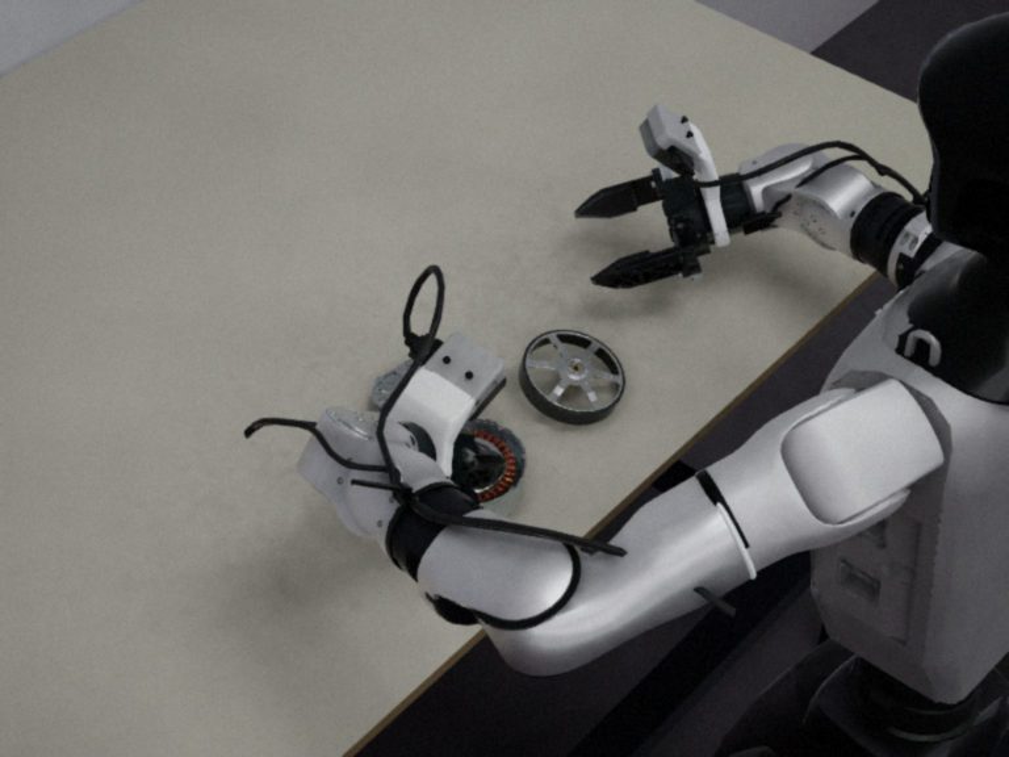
How far into the scene is the silver spoked rotor, counting from the camera?
A: 1.5 m B: 0.8 m
A
0.15 m of clearance, enough for the silver spoked rotor?
A: No B: Yes
B
